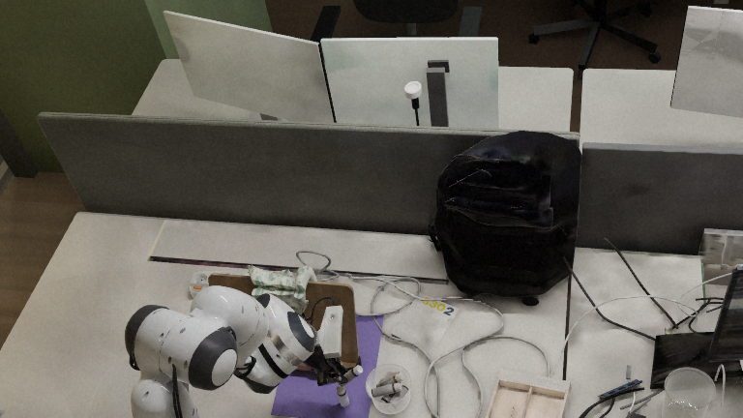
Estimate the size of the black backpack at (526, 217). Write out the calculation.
Actual span ≈ 38.4 cm
Edge pixels: (436, 205), (578, 224)
Span in pixels = √((578 − 436)² + (224 − 205)²) = 143 px
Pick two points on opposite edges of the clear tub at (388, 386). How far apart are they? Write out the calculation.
Actual span ≈ 12.6 cm
Edge pixels: (388, 363), (388, 413)
Span in pixels = 413 − 363 = 50 px
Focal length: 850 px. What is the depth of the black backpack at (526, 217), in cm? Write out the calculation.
Distance = focal length × actual span / span in pixels = 850 × 38.4 / 143 = 228.3 cm
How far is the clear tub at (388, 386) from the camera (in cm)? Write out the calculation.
Distance = focal length × actual span / span in pixels = 850 × 12.6 / 50 = 214.2 cm
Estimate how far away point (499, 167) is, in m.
2.121
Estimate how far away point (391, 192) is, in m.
2.489
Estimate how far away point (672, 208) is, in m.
2.288
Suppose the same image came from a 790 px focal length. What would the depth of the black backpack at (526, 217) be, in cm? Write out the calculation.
Distance = focal length × actual span / span in pixels = 790 × 38.4 / 143 = 212.1 cm
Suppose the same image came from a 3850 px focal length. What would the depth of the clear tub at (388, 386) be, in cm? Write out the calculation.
Distance = focal length × actual span / span in pixels = 3850 × 12.6 / 50 = 970.2 cm
